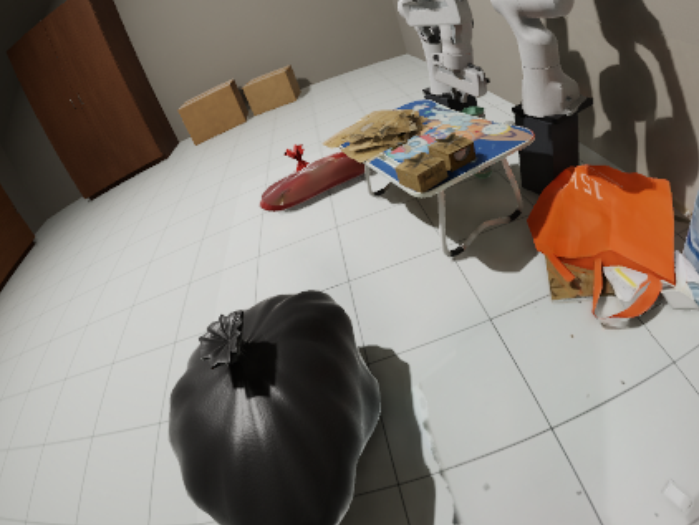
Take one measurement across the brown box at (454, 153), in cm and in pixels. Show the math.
True span ≈ 8.3 cm
Opposite edges: (446, 137), (462, 167)
Apparent span = √((462 - 446)² + (167 - 137)²) = 34 px
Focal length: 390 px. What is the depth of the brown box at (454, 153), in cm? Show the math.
Depth = focal length · true span / apparent span = 390 · 8.3 / 34 = 95.2 cm
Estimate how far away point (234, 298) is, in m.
1.198
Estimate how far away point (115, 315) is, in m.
1.341
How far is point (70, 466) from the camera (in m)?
0.788
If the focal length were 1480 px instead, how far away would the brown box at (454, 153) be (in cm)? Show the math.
Depth = focal length · true span / apparent span = 1480 · 8.3 / 34 = 361.3 cm
